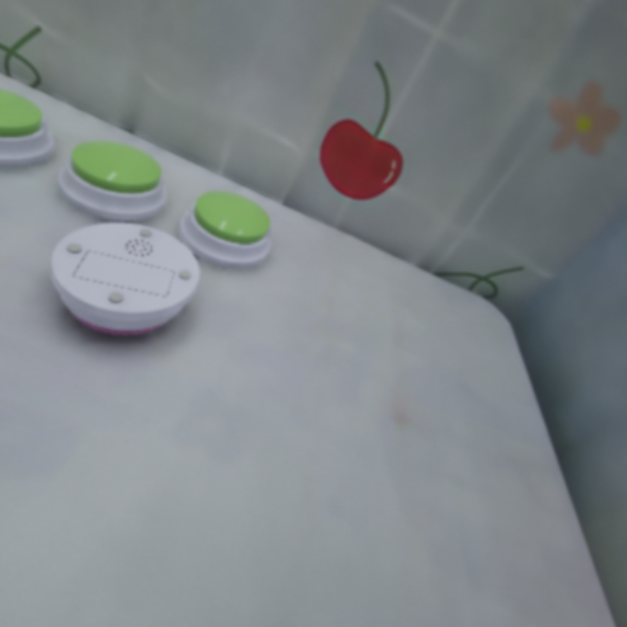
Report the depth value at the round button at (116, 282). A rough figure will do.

10 inches

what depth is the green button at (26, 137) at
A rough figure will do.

14 inches

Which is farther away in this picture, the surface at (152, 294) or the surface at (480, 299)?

the surface at (480, 299)

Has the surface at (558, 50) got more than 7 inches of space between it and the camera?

yes

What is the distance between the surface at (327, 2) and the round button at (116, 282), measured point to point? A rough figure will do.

12 inches

